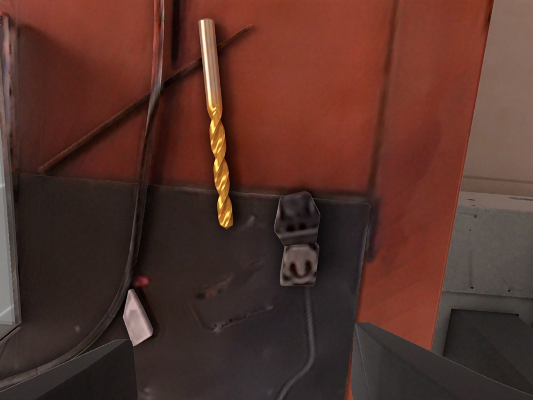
- L/R of the thin reddish-brown rod at pixel <125, 112> w.r.t. gripper: left
- hand lateral shift for the cord at pixel <150, 127>: left 0.049 meters
- Cam-frame end effector up/down to face the thin reddish-brown rod at pixel <125, 112>: up
